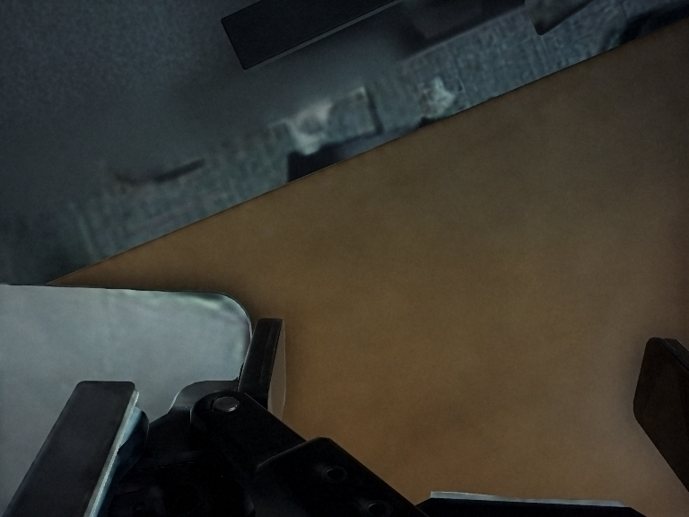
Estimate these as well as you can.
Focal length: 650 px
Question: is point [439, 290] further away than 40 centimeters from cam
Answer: no

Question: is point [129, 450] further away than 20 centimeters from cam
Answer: no

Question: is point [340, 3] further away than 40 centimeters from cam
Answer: yes

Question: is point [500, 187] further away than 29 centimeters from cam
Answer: no

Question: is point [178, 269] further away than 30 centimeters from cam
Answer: no

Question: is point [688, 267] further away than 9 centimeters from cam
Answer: yes

